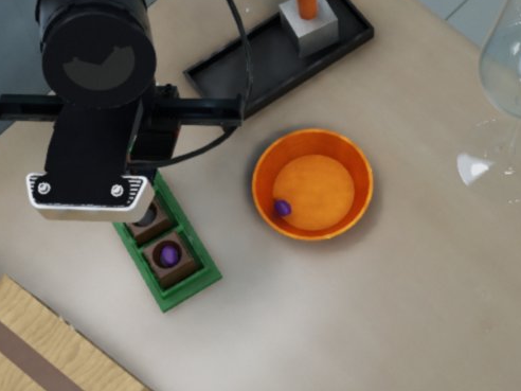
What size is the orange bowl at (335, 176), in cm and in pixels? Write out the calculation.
Physical size ≈ 9.5 cm
Opposite edges: (252, 184), (372, 184)
Size in pixels = 372 − 252 = 120 px
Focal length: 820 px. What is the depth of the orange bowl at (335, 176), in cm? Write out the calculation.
Distance = focal length × physical size ÷ size in pixels = 820 × 9.5 ÷ 120 = 64.9 cm
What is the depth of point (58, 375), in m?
0.57
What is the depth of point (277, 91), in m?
0.69
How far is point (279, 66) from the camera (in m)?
0.71
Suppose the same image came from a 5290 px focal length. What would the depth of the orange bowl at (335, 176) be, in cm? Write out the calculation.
Distance = focal length × physical size ÷ size in pixels = 5290 × 9.5 ÷ 120 = 418.8 cm
